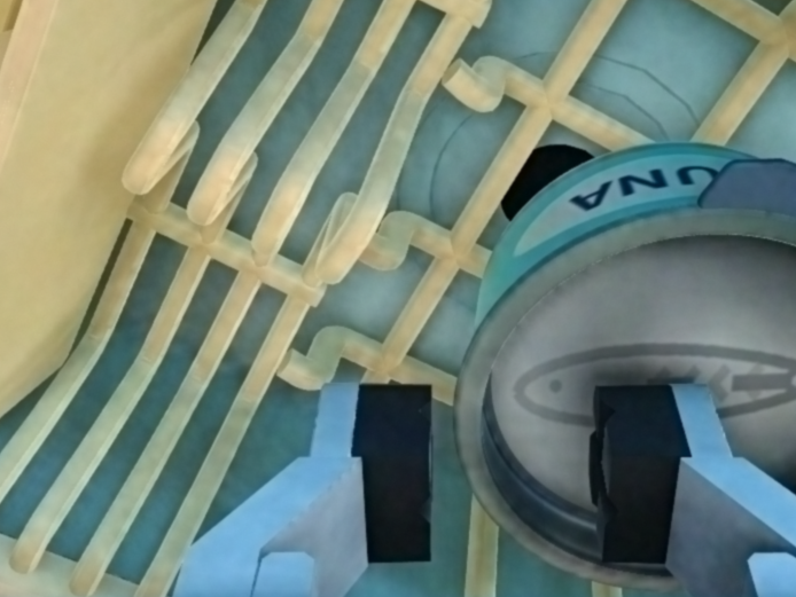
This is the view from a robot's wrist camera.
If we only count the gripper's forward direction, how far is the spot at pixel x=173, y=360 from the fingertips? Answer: 3.4cm
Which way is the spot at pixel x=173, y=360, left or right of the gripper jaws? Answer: left
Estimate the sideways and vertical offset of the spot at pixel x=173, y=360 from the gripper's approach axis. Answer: left: 5.6cm / down: 1.5cm
